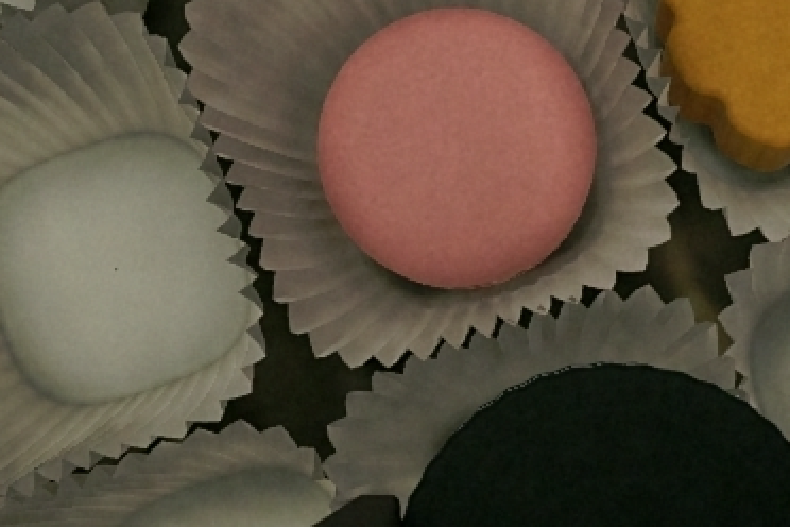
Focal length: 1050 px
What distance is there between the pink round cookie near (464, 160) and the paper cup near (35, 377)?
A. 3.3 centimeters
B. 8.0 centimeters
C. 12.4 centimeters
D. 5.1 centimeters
B. 8.0 centimeters
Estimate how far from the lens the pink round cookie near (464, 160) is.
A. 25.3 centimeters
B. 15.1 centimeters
B. 15.1 centimeters
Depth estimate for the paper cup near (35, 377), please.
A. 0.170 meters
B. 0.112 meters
A. 0.170 meters
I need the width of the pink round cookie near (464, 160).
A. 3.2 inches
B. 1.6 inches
B. 1.6 inches
